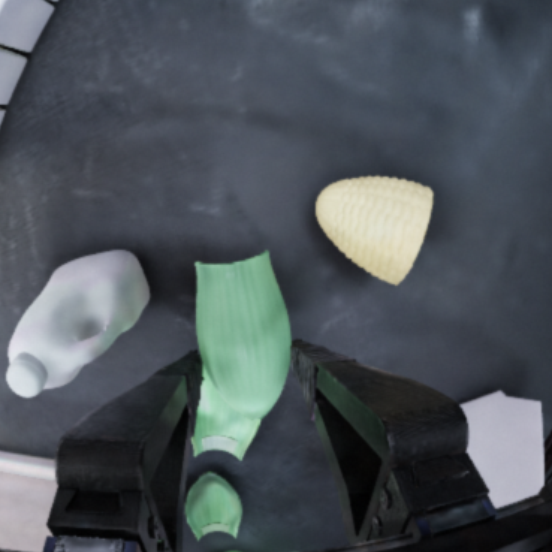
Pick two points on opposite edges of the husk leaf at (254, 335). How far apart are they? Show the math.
Real size ≈ 3.3 cm
Endpoints: (199, 345), (289, 330)
Apparent size = √((289 − 199)² + (345 − 330)²) = 91 px
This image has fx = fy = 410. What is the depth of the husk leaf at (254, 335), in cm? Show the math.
Distance = focal length × real size / apparent size = 410 × 3.3 / 91 = 14.9 cm
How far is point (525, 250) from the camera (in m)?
0.166
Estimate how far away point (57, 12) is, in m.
0.113
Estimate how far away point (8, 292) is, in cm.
16.4
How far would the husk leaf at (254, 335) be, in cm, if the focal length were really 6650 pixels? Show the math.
Distance = focal length × real size / apparent size = 6650 × 3.3 / 91 = 241.2 cm
